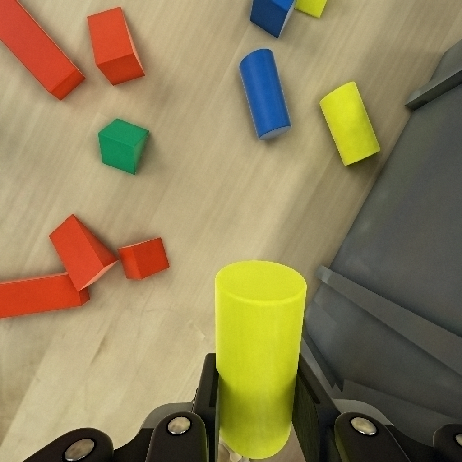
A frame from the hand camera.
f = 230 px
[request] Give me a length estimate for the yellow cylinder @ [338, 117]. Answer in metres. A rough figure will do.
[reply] Around 0.06 m long.
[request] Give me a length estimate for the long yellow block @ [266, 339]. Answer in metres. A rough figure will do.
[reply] Around 0.07 m long.
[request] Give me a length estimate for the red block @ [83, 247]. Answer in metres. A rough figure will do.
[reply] Around 0.06 m long.
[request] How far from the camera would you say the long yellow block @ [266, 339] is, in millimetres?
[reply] About 64 mm from the camera.
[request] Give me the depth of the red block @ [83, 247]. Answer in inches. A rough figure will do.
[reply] 8 in or so.
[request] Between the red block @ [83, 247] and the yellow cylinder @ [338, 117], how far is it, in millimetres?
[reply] It comes to 240 mm.
